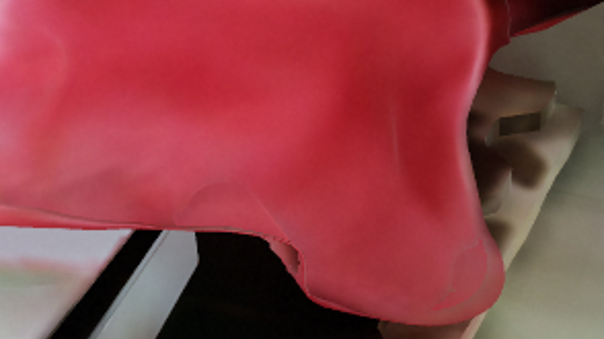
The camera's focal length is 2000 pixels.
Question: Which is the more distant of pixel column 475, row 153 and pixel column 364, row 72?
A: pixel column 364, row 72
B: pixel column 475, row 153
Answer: B

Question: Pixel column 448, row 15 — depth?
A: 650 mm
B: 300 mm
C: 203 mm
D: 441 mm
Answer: A

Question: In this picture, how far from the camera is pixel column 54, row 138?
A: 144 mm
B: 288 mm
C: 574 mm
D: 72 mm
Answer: C

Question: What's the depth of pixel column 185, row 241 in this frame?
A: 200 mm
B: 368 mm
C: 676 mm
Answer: C

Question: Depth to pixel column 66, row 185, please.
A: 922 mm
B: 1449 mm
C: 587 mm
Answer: C

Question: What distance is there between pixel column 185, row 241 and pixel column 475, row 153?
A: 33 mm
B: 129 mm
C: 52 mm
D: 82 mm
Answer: B

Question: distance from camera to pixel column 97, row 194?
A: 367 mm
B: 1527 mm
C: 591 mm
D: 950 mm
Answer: C

